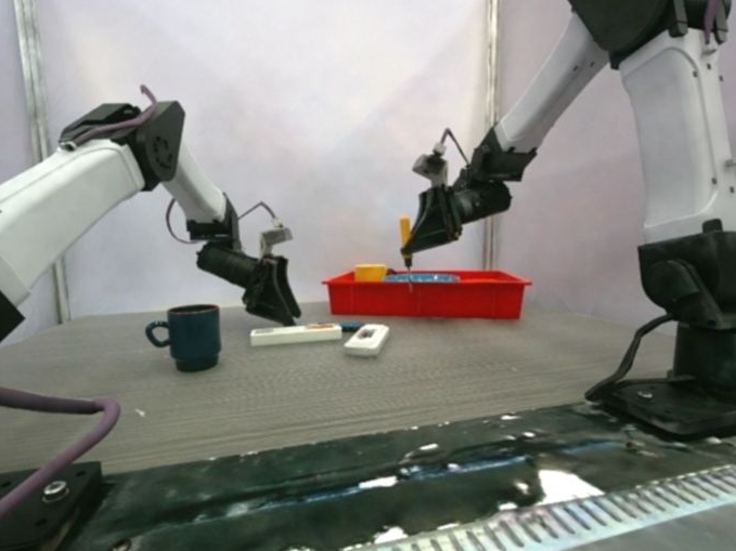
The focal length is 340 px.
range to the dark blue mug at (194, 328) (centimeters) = 42.3
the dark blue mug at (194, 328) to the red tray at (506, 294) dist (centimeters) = 57.7
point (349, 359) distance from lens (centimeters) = 48.2
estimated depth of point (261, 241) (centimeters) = 59.9
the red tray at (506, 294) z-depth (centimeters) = 71.2
